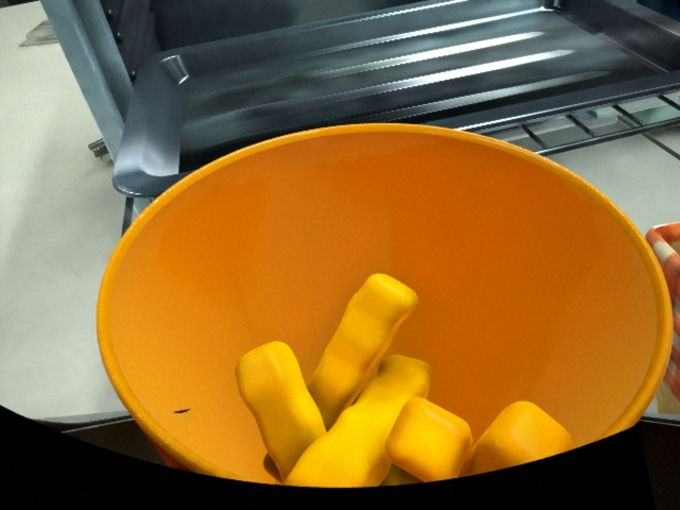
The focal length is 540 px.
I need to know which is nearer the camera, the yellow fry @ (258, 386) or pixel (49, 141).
The nearer one is the yellow fry @ (258, 386).

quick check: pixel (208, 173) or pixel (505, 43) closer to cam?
Pixel (208, 173) is closest.

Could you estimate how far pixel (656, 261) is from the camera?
7.4 cm or so.

